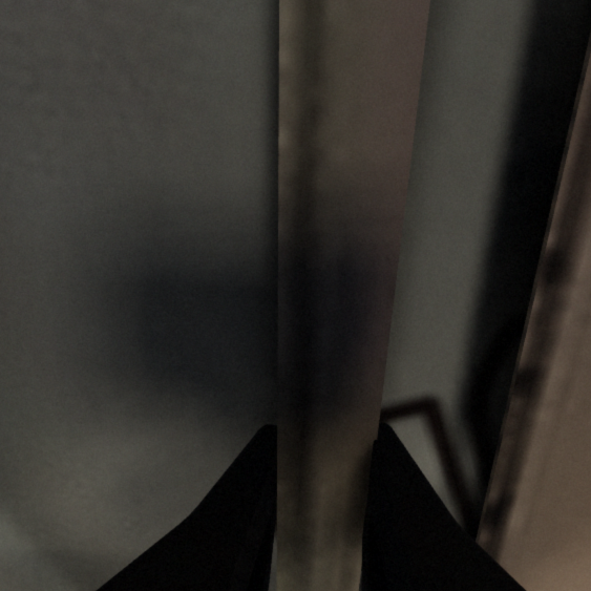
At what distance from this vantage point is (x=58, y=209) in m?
0.108

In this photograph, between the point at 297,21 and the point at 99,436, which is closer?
the point at 297,21

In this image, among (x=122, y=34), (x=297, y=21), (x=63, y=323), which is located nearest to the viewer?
(x=297, y=21)

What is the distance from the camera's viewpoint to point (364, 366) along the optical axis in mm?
93

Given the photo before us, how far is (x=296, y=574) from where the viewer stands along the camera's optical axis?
4.46 inches

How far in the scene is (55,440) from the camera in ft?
0.430

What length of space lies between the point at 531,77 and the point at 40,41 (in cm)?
7.1

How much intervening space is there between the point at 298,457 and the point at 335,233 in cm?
3.8

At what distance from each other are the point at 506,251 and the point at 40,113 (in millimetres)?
77

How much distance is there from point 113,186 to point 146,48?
22mm

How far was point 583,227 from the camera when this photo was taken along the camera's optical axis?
0.081 metres

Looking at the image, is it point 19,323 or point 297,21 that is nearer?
point 297,21

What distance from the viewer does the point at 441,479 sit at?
12.9cm

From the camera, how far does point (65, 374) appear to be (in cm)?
12.3

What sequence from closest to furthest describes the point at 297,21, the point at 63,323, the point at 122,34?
the point at 297,21 < the point at 122,34 < the point at 63,323

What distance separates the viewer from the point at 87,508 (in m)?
0.139

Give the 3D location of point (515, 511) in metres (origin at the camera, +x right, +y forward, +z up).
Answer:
(0.035, 0.103, -0.034)

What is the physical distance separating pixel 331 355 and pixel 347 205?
2.2 centimetres

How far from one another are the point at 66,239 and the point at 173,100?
0.031 m

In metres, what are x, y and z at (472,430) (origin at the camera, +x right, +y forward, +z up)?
(0.033, 0.123, -0.026)

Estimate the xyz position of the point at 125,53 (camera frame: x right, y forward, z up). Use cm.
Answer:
(-2.5, 9.5, 3.6)

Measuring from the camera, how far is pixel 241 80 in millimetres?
96

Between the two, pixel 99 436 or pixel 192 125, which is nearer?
pixel 192 125
